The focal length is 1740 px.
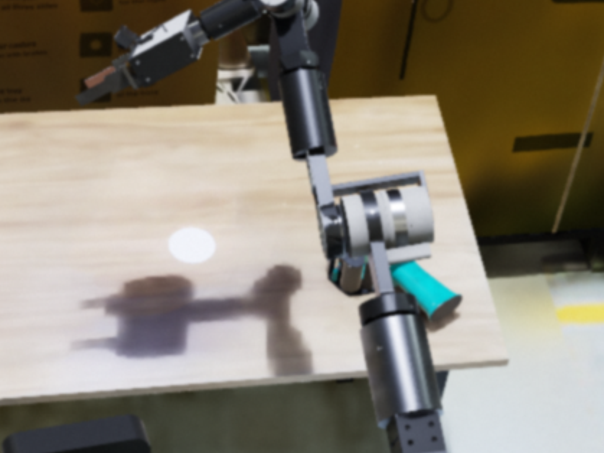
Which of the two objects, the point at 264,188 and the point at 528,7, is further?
the point at 528,7

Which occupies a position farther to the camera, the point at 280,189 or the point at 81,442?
the point at 280,189

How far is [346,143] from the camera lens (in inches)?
120.45

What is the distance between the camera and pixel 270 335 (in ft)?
9.05

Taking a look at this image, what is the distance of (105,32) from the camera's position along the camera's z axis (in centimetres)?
312.1

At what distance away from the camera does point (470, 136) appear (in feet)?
11.53

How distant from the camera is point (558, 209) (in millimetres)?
3741

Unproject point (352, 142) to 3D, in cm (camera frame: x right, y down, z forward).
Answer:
(8.9, -14.8, 306.3)

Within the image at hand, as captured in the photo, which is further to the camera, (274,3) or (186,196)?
(186,196)

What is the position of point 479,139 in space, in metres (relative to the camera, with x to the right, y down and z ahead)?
(0.359, -0.177, 3.527)

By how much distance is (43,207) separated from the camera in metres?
2.89

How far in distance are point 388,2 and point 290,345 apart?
773mm

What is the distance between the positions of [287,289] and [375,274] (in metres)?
0.58

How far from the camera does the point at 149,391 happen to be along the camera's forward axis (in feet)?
8.79

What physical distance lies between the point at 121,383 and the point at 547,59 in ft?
3.88

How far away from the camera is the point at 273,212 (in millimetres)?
2934

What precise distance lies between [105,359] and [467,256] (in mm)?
638
